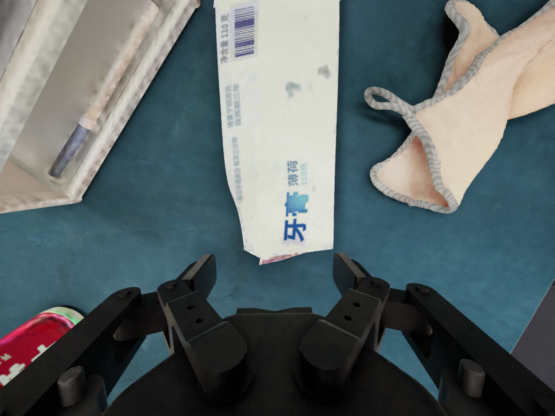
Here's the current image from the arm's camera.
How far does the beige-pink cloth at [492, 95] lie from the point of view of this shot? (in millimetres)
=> 133 millimetres
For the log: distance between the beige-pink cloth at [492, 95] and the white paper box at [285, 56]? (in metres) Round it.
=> 0.14 metres
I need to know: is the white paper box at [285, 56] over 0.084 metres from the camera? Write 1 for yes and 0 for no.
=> 1
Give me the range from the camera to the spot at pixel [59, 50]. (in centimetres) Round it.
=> 11 centimetres
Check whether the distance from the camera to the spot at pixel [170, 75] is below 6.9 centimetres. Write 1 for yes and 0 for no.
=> 0
